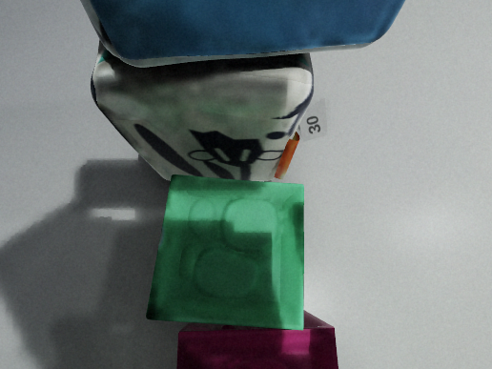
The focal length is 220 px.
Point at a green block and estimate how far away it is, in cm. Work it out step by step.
Pixel: (210, 258)
Edge pixels: (158, 246), (304, 256)
Size in pixels = √((304 − 158)² + (256 − 246)²) = 146 px
True size ≈ 5.3 cm
Depth = focal length × true size / size in pixels = 220 × 5.3 / 146 = 8.0 cm
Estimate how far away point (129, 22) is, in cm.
5.0
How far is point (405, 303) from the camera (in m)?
0.127
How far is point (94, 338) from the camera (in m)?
0.123
